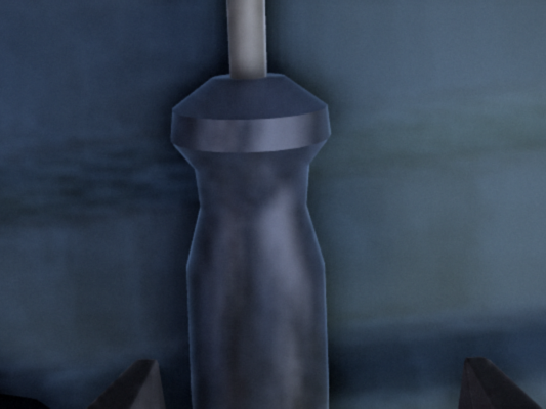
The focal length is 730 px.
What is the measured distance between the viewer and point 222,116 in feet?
0.293

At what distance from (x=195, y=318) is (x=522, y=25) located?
0.207ft

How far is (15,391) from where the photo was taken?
13.2cm

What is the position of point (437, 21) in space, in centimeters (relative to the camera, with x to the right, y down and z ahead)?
(2.4, -2.6, 10.5)

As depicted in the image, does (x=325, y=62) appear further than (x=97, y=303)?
No

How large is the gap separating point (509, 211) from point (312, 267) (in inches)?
1.67

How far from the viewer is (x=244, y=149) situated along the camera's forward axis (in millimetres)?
89

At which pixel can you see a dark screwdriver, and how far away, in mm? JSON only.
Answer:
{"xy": [246, 352], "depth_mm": 98}

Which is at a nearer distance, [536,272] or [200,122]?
[200,122]

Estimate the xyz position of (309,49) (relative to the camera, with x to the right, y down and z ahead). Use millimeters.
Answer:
(5, -23, 106)

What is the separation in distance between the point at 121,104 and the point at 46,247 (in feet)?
0.106

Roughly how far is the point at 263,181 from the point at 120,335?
0.053 meters

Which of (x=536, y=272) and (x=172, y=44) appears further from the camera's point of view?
(x=536, y=272)

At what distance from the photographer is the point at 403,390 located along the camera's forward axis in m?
0.125

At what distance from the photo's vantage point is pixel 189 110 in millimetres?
92

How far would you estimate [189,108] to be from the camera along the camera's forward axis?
0.093m

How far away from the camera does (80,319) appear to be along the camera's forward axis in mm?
129

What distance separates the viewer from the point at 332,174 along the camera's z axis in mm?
121
